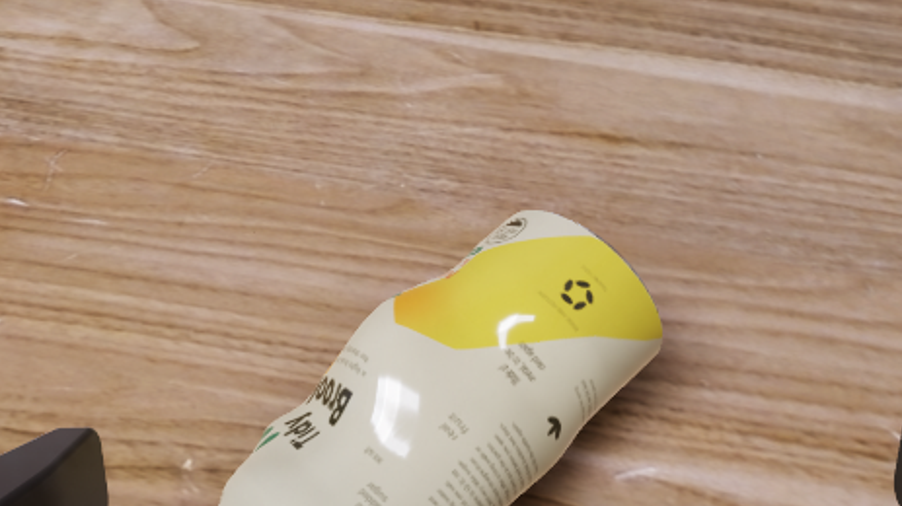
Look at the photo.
[request] Estimate the left/right move needed to align the gripper with pixel <84, 41>. Give it in inches. Roughly is fine. Don't use digits.
[reply] Six inches to the left.
[request] What's the range from the camera to pixel <84, 41>? Give it in inches. Roughly is fine. Don't use digits.
[reply] Seventeen inches.
